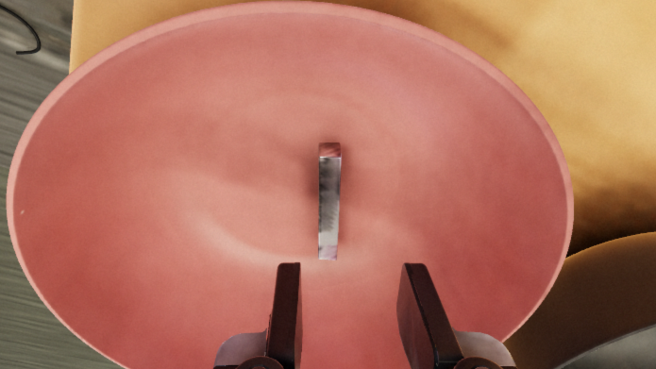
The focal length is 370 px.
> What move in the plane at right angles to the fingers makes the tool tip face the short bar at pixel <329, 190> head-on?
It needs 0.005 meters to the left and 0.012 meters up.
> Would moving the gripper 0.021 meters in its pointing direction leave it still before the short bar at pixel <329, 190>?
Yes
> how much distance between gripper fingers and pixel <474, 304>
The gap is 0.066 meters.
> How much reach is still needed along the approach axis to get level with pixel <134, 129>?
I'd say 0.036 meters.
> Along the gripper's forward direction, how far do the fingertips have left to pixel <475, 38>?
Estimated 0.055 meters.
> The gripper must shift which way to line up with pixel <134, 129>, left or right?
That's left.
> To aim at pixel <475, 38>, where should the TCP go, across and up or down?
You'd go 0.047 meters to the right and 0.069 meters up.
